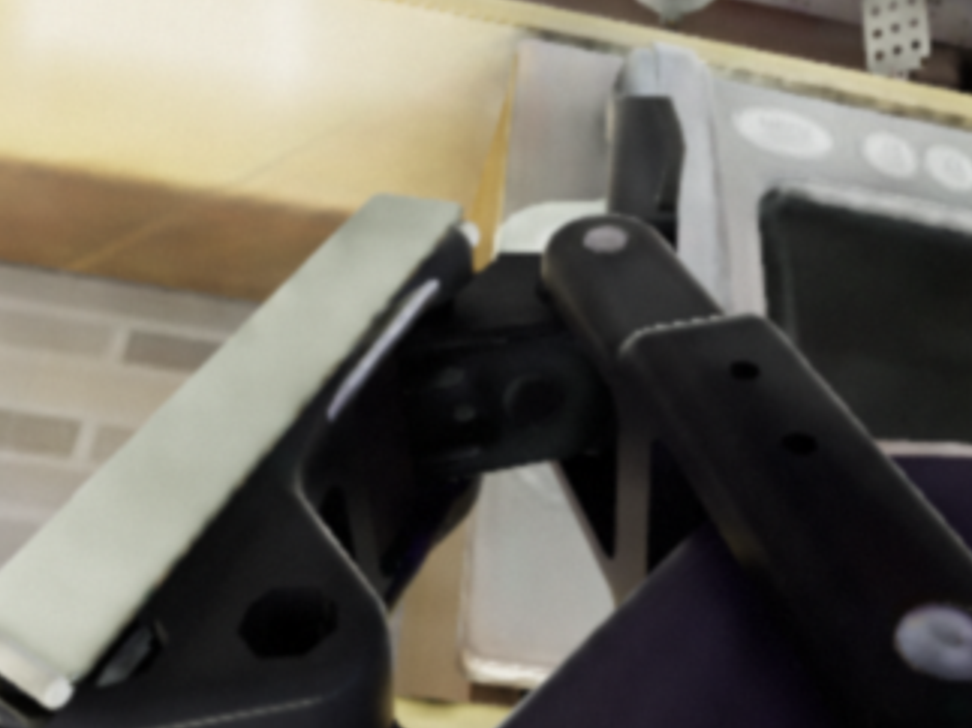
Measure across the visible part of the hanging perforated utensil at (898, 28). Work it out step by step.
Actual size ≈ 2.6 cm
Endpoints: (864, 32), (926, 26)
Size in the image = √((926 − 864)² + (32 − 26)²) = 62 px
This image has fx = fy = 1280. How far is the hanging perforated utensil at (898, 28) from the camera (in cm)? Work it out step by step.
Depth = focal length × actual size ÷ size in the image = 1280 × 2.6 ÷ 62 = 53.7 cm
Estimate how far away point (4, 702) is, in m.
0.07
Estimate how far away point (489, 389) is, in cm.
11.9
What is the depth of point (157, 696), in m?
0.07
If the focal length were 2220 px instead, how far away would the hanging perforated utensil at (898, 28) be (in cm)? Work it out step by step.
Depth = focal length × actual size ÷ size in the image = 2220 × 2.6 ÷ 62 = 93.1 cm
